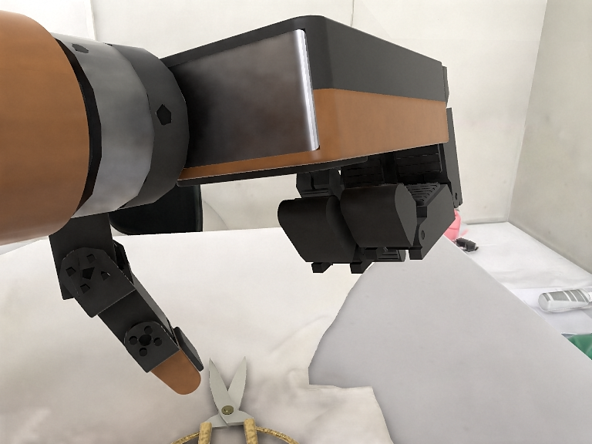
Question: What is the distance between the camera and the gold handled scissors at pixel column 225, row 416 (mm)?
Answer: 414 mm

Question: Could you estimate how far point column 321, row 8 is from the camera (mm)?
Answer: 1455 mm

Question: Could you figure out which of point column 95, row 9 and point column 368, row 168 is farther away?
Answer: Point column 95, row 9

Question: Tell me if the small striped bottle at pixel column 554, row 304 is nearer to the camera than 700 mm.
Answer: No

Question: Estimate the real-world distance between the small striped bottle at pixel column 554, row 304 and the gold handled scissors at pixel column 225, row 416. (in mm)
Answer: 1043 mm

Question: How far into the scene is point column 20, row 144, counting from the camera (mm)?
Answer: 89 mm

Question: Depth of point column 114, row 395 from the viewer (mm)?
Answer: 448 mm

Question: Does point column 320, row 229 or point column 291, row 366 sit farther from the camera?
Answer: Point column 291, row 366

